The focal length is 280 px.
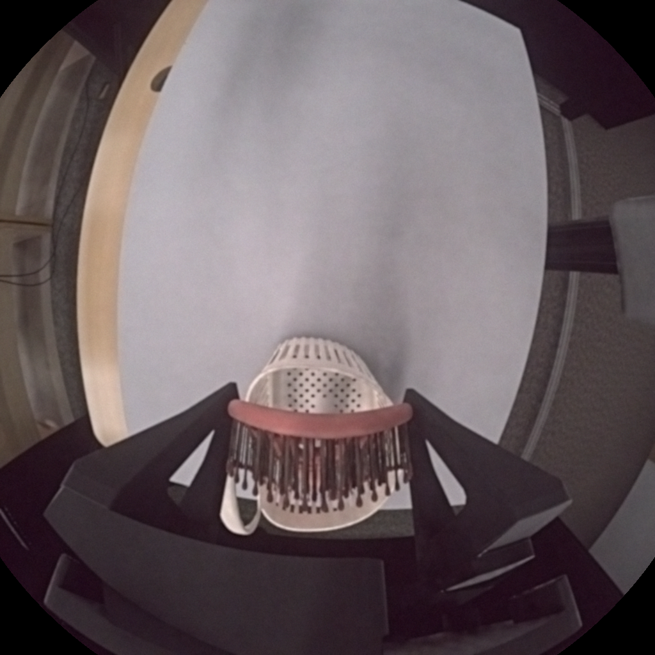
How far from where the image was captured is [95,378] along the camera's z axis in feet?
0.954

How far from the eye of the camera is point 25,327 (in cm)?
89.0

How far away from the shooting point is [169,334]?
0.263 meters

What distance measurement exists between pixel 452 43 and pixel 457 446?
1.497 ft

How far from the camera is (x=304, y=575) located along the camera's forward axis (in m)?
0.031

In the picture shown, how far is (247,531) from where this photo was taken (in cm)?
13.8

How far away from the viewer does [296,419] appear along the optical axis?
71 mm

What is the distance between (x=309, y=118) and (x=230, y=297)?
203 mm

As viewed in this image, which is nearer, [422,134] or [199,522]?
[199,522]

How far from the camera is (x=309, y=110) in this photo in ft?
0.733

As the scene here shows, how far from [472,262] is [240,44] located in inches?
15.17

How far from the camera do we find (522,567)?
2.527 ft

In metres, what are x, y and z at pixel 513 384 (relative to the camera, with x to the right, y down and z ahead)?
(0.237, 0.072, 0.291)

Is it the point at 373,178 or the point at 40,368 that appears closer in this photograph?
the point at 373,178

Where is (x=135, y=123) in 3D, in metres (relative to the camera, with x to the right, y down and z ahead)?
(-0.252, -0.268, 0.227)

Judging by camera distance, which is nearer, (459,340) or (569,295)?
(459,340)

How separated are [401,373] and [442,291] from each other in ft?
0.315
